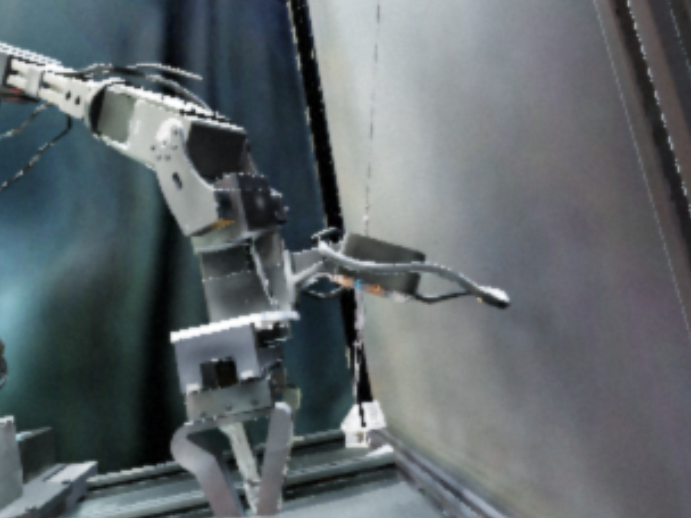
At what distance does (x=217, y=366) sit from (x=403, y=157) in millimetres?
263

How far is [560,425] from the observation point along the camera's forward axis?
0.282 meters

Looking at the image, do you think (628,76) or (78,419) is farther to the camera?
(78,419)

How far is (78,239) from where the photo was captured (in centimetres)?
79.0

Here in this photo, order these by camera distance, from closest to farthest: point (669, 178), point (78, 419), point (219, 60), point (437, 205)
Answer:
1. point (669, 178)
2. point (437, 205)
3. point (78, 419)
4. point (219, 60)

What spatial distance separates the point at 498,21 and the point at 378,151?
267 mm

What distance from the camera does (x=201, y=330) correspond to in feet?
0.800

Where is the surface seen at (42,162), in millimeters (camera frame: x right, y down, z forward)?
(-435, -140, 770)

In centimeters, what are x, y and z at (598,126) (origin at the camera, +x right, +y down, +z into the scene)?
(9.9, -5.3, 21.2)

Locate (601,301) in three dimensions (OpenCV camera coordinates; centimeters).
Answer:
(10.5, 1.6, 23.1)

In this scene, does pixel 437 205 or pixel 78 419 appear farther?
pixel 78 419

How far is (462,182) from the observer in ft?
1.142

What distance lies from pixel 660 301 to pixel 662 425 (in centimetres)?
4.7

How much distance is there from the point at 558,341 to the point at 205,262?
18.8cm

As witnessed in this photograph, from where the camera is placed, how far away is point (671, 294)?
0.192m

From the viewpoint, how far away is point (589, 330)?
0.243m

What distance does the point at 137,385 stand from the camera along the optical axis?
0.701 metres

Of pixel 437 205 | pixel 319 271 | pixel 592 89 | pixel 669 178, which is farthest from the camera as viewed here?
pixel 437 205

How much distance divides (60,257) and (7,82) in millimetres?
397

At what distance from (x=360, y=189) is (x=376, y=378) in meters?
0.236

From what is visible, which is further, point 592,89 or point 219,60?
point 219,60

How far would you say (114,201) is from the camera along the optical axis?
76.0 centimetres

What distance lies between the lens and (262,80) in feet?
2.521
